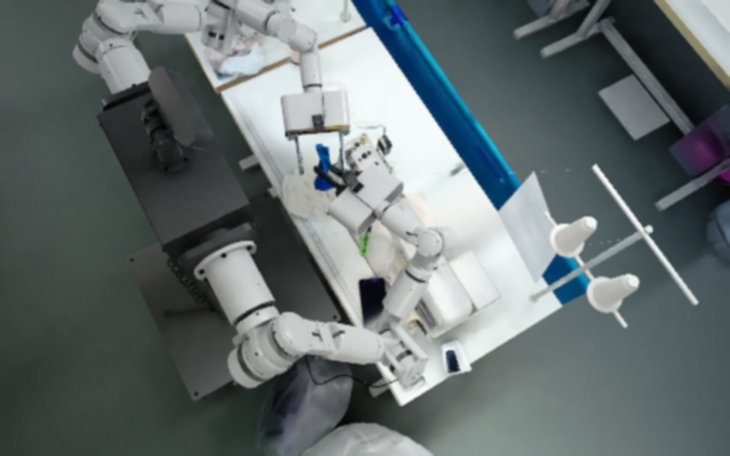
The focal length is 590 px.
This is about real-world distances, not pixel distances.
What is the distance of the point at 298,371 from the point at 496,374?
81.8 centimetres

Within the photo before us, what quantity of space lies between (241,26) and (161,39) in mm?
1108

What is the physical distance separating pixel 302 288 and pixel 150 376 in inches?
27.55

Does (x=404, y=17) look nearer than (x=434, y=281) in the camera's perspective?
No

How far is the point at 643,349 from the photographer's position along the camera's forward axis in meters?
2.468

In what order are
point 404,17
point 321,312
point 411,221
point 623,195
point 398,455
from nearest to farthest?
point 411,221 < point 398,455 < point 404,17 < point 321,312 < point 623,195

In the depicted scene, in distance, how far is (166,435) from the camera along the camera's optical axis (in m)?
2.178

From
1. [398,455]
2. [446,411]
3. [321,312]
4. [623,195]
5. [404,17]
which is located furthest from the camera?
[623,195]

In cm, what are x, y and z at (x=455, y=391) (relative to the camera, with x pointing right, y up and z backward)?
(36.0, -64.8, -233.5)

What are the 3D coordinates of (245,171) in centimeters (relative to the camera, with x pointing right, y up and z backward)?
(-51.8, 24.5, -255.9)

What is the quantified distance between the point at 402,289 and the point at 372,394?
1099mm

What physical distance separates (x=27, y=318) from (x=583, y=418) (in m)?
2.215

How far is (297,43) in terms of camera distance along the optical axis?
139.0 centimetres

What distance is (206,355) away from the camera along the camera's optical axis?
2008 millimetres

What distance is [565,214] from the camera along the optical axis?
2.642 metres

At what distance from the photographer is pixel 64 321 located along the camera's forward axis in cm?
227.7

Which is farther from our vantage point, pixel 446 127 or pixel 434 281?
pixel 446 127

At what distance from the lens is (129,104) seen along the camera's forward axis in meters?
1.147

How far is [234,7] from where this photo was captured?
1.477 metres

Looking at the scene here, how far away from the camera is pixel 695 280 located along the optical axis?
8.524ft

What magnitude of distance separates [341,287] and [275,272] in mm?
549

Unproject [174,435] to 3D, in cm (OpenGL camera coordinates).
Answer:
(-70.6, -77.0, -218.1)

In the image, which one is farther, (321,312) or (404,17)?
(321,312)
